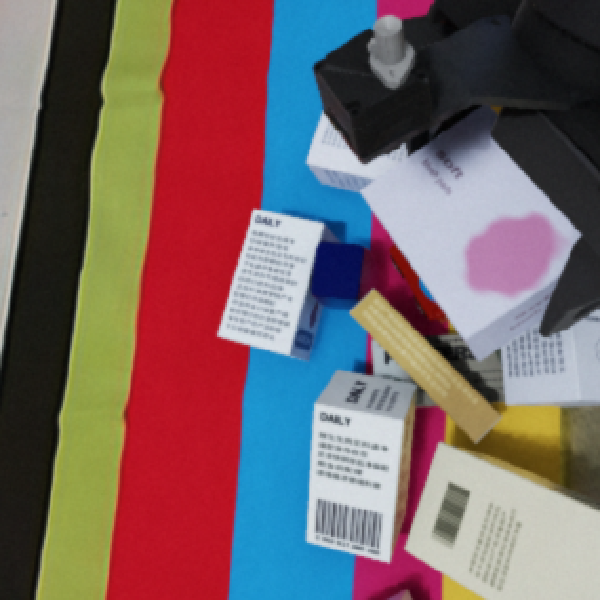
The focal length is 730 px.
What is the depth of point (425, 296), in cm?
36.8
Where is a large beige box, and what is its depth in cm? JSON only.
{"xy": [583, 564], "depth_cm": 26.4}
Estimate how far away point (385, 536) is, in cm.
32.3
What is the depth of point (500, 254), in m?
0.295
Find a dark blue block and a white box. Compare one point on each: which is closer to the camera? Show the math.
Dark blue block: pixel (345, 273), depth ≈ 34.8 cm
White box: pixel (378, 442), depth ≈ 31.5 cm
Depths: 31.5 < 34.8
Answer: white box
